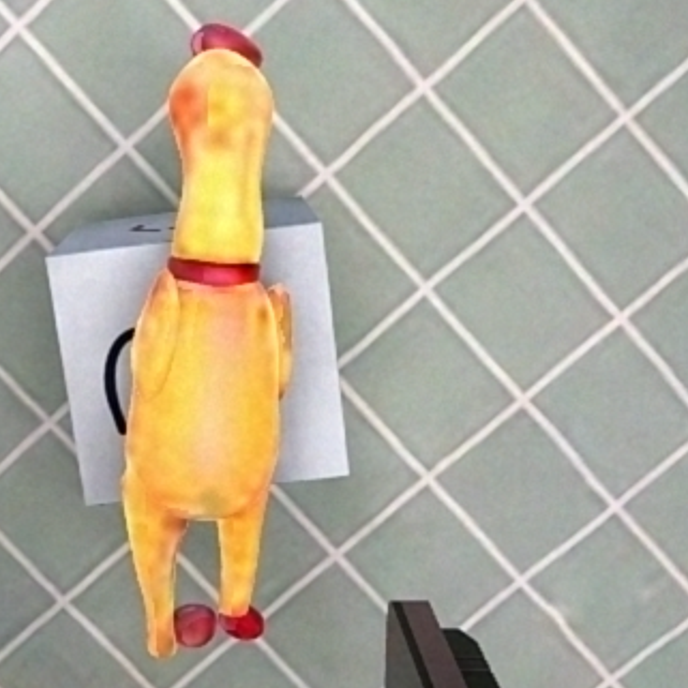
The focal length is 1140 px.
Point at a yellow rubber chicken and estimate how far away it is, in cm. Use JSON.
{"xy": [211, 371], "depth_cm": 25.0}
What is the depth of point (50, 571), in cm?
37.3
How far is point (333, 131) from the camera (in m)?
0.34
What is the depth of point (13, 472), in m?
0.37
